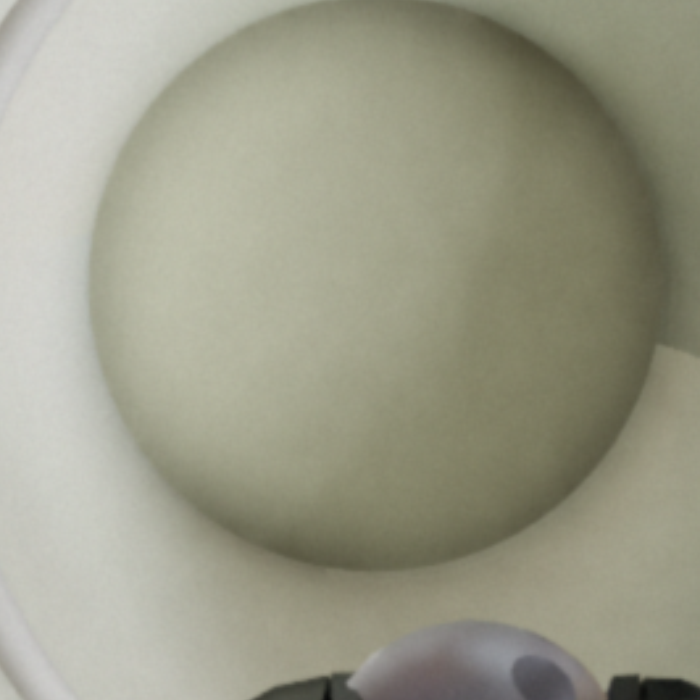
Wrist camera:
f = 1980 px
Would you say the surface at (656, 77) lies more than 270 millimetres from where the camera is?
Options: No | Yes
No
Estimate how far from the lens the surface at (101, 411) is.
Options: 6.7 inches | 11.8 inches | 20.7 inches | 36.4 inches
6.7 inches
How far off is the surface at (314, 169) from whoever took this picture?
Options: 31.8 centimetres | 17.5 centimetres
17.5 centimetres
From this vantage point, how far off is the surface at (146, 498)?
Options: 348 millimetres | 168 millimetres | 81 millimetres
168 millimetres
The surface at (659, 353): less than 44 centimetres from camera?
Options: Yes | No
Yes
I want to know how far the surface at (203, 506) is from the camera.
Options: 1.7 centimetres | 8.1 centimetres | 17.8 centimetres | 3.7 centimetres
17.8 centimetres
